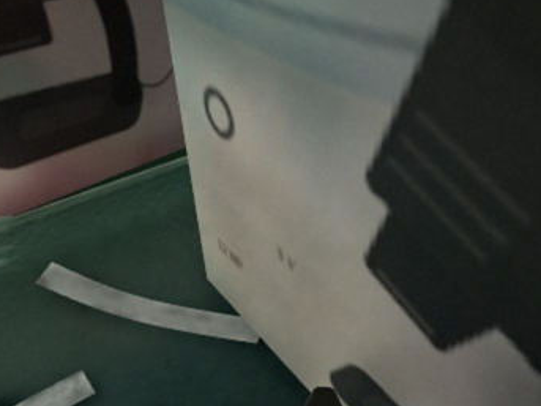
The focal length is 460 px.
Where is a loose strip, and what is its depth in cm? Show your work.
Position in the image: (133, 307)
Opposite edges: (40, 276), (258, 338)
Apparent size = √((258 - 40)² + (338 - 276)²) = 227 px
Real size ≈ 8.2 cm
Distance from the camera = focal length · real size / apparent size = 460 · 8.2 / 227 = 16.6 cm
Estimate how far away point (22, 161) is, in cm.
19.6
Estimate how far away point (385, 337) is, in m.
0.099
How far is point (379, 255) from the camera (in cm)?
8.8
